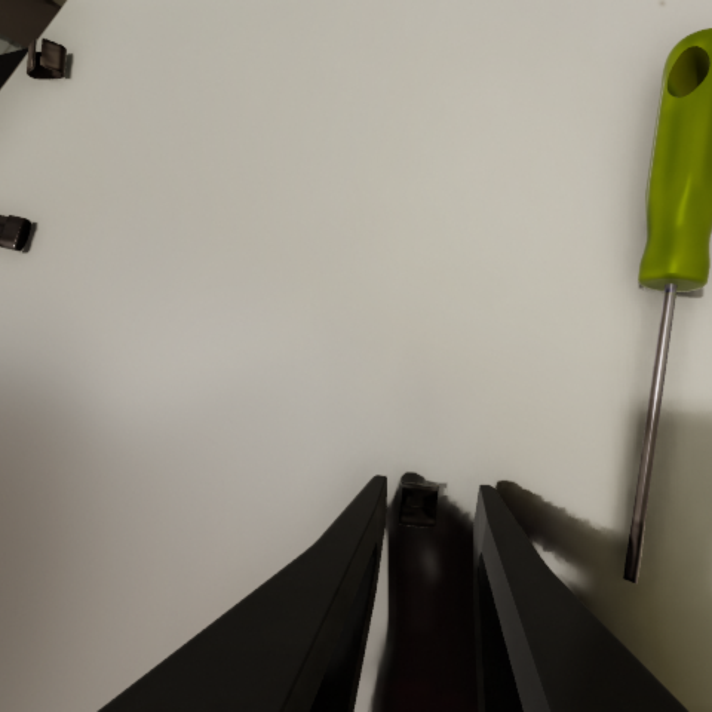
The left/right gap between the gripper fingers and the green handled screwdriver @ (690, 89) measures 6.9 cm right.
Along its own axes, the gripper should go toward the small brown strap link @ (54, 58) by 11.7 cm left and 9.9 cm up.
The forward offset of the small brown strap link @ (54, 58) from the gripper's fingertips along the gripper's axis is 7.1 cm.
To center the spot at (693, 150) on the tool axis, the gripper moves 6.2 cm right and 7.6 cm up.
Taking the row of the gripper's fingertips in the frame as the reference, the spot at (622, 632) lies below it.
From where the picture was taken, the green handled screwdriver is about 12.7 cm away.
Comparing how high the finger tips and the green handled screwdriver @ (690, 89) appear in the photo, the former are lower.
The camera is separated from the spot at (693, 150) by 11.2 cm.
